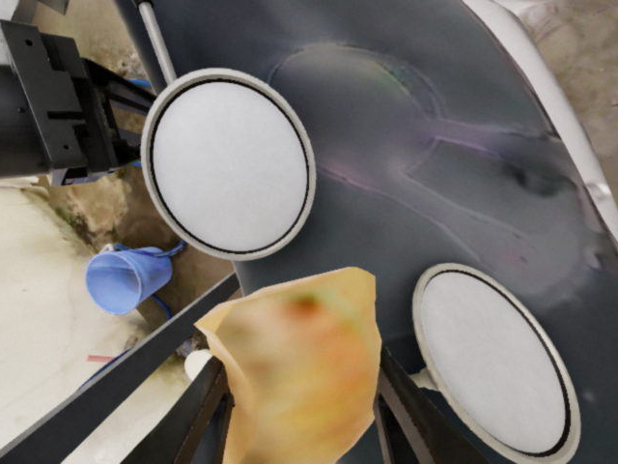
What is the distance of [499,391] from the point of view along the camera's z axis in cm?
15.6

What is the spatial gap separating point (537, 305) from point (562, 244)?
4.9 centimetres

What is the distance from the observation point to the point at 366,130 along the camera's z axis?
0.732 ft

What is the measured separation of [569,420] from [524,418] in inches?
1.30

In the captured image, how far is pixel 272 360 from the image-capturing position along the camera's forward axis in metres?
0.068

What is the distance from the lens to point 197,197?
154 millimetres

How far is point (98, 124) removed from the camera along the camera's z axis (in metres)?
0.141

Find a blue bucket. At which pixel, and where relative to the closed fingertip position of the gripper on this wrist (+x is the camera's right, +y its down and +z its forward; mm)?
[139,268], offset (-658, 93, 833)

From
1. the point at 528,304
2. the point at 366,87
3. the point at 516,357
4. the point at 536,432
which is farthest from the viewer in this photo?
the point at 366,87

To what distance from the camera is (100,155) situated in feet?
0.464

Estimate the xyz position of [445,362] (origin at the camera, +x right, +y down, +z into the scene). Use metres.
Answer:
(0.077, 0.075, 0.154)

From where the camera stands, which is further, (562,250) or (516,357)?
(562,250)

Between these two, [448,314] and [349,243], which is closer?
[448,314]

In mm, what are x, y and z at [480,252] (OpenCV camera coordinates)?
(126, 15, 201)

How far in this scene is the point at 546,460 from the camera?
0.143m

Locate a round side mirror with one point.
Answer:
(478,354)

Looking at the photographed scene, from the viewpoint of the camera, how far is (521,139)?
0.687 ft

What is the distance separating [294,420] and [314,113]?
231mm

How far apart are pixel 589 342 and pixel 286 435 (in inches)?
9.49
